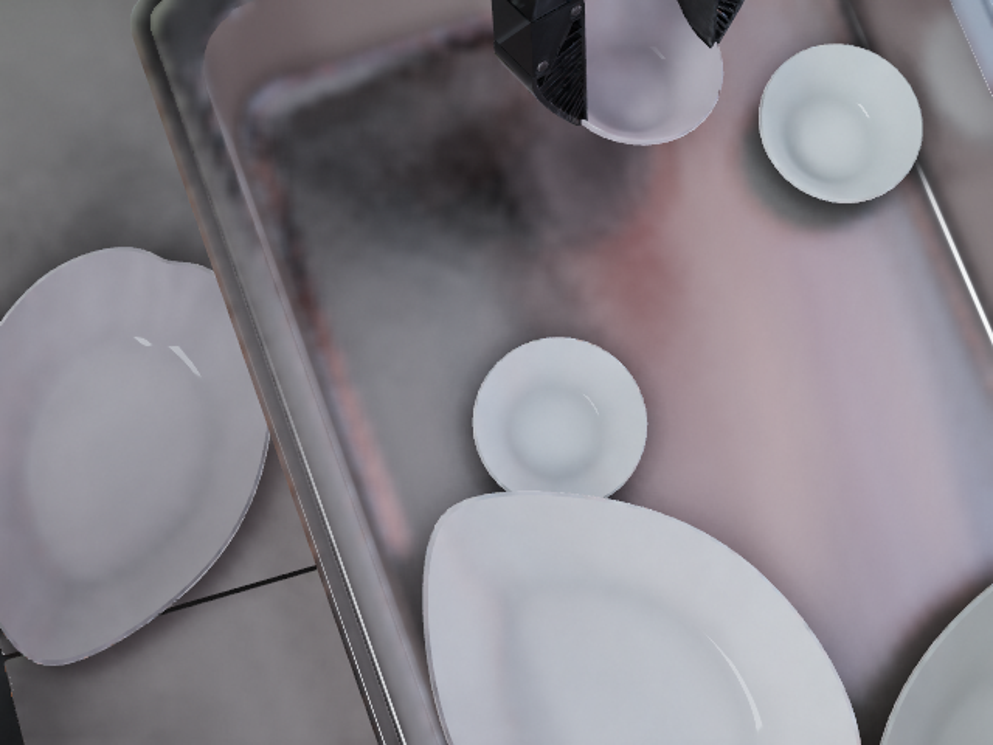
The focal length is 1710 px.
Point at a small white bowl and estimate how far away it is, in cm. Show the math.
Pixel: (829, 134)
Endpoints: (782, 64), (899, 182)
Size in the image = √((899 - 782)² + (182 - 64)²) = 166 px
Actual size ≈ 7.1 cm
Distance = focal length · actual size / size in the image = 1710 · 7.1 / 166 = 73.1 cm
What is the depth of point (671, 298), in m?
0.729
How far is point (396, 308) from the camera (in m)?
0.719
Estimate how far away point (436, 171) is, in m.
0.733
